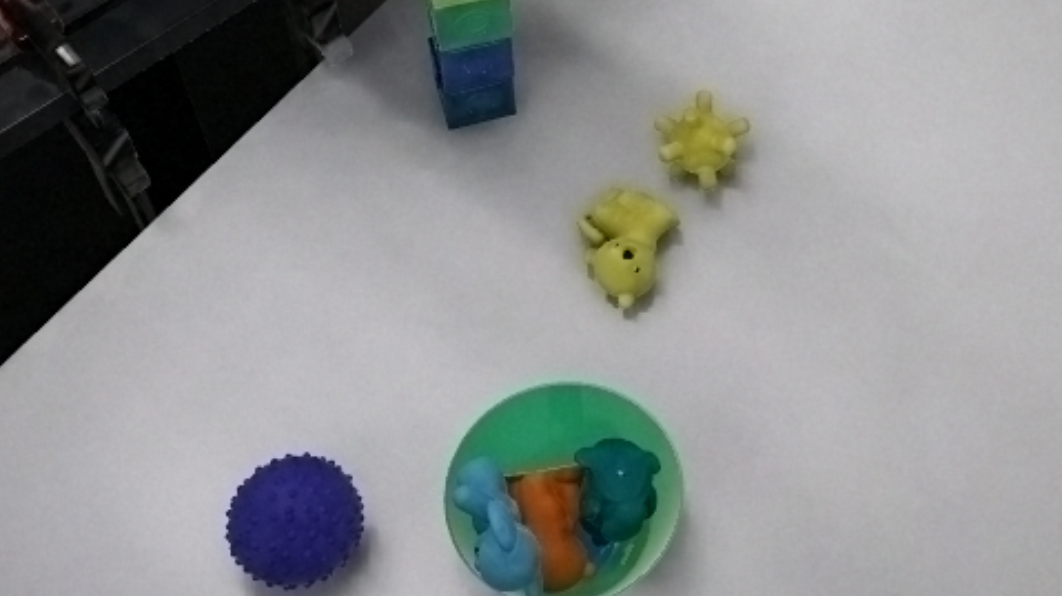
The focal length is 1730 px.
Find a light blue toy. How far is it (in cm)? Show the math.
Pixel: (508, 557)
Opposite edges: (474, 458), (518, 591)
Size in pixels = sqrt((518 - 474)^2 + (591 - 458)^2) = 140 px
True size: about 9.1 cm
Distance = focal length * true size / size in pixels = 1730 * 9.1 / 140 = 112.5 cm
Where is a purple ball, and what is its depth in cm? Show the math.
Pixel: (276, 530)
Opposite edges: (230, 550), (356, 494)
Size in pixels = sqrt((356 - 230)^2 + (550 - 494)^2) = 138 px
True size: about 8.3 cm
Distance = focal length * true size / size in pixels = 1730 * 8.3 / 138 = 104.1 cm
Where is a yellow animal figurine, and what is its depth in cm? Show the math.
Pixel: (635, 227)
Opposite edges: (594, 272), (662, 204)
Size in pixels = sqrt((662 - 594)^2 + (272 - 204)^2) = 96 px
True size: about 7.2 cm
Distance = focal length * true size / size in pixels = 1730 * 7.2 / 96 = 129.8 cm
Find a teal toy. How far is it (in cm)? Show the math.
Pixel: (608, 497)
Opposite edges: (615, 438), (623, 540)
Size in pixels = sqrt((623 - 615)^2 + (540 - 438)^2) = 102 px
True size: about 6.4 cm
Distance = focal length * true size / size in pixels = 1730 * 6.4 / 102 = 108.5 cm
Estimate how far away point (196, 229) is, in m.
1.280
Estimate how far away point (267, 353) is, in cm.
122.7
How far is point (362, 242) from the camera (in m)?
1.283
